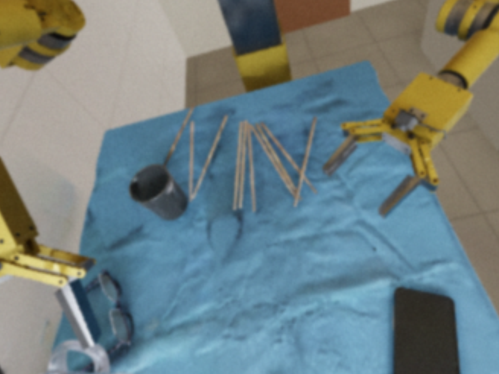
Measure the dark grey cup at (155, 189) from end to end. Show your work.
True span ≈ 12.2 cm
Edge pixels: (137, 171), (181, 215)
Apparent span = √((181 - 137)² + (215 - 171)²) = 62 px
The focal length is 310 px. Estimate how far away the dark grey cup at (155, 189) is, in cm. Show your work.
Distance = focal length × true span / apparent span = 310 × 12.2 / 62 = 61.0 cm
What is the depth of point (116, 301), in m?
0.543
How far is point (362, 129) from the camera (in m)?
0.476
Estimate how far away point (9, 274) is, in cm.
29.7
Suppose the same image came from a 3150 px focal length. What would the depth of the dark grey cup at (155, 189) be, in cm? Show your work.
Distance = focal length × true span / apparent span = 3150 × 12.2 / 62 = 619.8 cm
